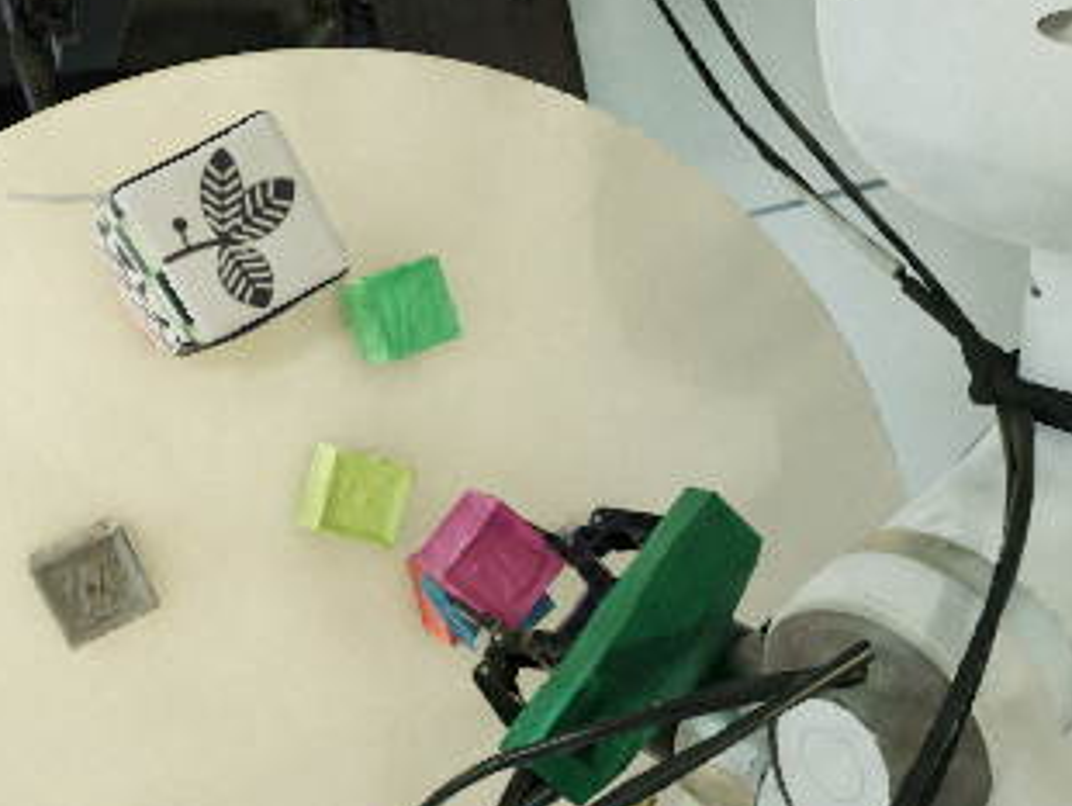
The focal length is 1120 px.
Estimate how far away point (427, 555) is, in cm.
64.1
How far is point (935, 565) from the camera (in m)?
0.37
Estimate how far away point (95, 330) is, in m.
0.69
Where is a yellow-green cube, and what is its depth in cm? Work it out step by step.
Pixel: (330, 510)
Endpoints: (344, 539), (366, 456)
Apparent span = sqrt((366 - 344)^2 + (539 - 456)^2) = 86 px
Real span: about 5.4 cm
Distance from the camera = focal length * real span / apparent span = 1120 * 5.4 / 86 = 70.3 cm
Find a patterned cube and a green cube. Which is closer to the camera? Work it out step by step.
Patterned cube: at (181, 216), depth: about 47.9 cm
Green cube: at (406, 326), depth: about 71.2 cm
Comparison: 47.9 < 71.2
Closer: patterned cube
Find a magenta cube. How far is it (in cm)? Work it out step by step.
Pixel: (496, 541)
Endpoints: (461, 598), (522, 519)
Apparent span = sqrt((522 - 461)^2 + (598 - 519)^2) = 100 px
Real span: about 5.4 cm
Distance from the camera = focal length * real span / apparent span = 1120 * 5.4 / 100 = 60.5 cm
